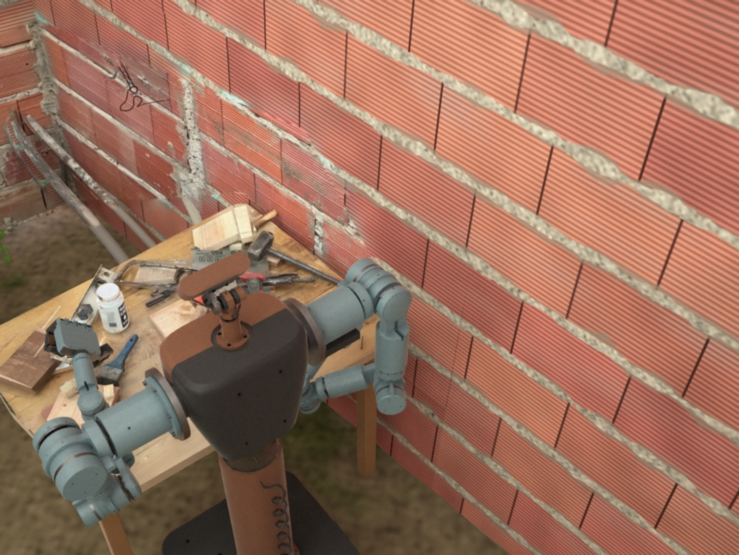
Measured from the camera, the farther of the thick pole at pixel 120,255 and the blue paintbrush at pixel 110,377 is the thick pole.
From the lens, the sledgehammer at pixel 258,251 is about 272cm away.
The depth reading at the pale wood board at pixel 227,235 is 279cm.
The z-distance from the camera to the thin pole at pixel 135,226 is 366cm.
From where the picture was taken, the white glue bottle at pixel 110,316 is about 250cm away.
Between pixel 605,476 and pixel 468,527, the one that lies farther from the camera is pixel 468,527.
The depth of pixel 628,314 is 203cm.
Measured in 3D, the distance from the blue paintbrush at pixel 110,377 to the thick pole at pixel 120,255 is 109cm.
